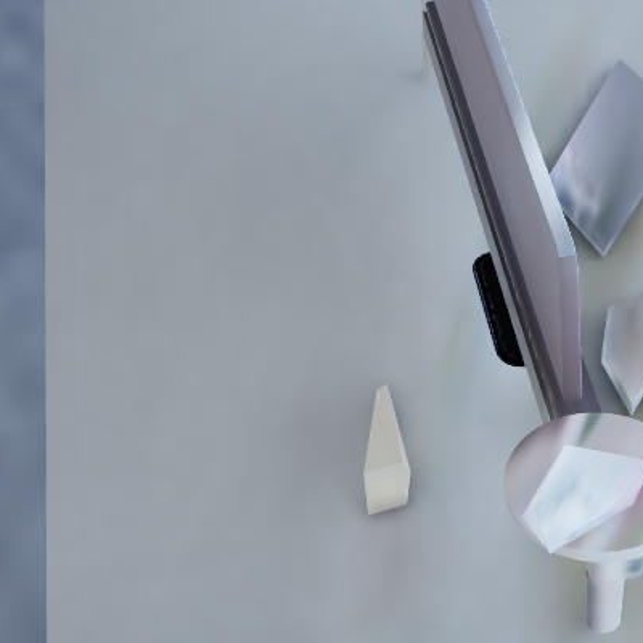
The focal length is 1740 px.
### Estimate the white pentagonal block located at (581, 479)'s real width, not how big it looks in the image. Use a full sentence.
The white pentagonal block located at (581, 479) measures 8 centimetres across.

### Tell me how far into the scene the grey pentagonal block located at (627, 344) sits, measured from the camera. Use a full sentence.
The distance between the lens and the grey pentagonal block located at (627, 344) is 206 centimetres.

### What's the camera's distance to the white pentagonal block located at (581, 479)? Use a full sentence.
The distance from the camera to the white pentagonal block located at (581, 479) is 171 centimetres.

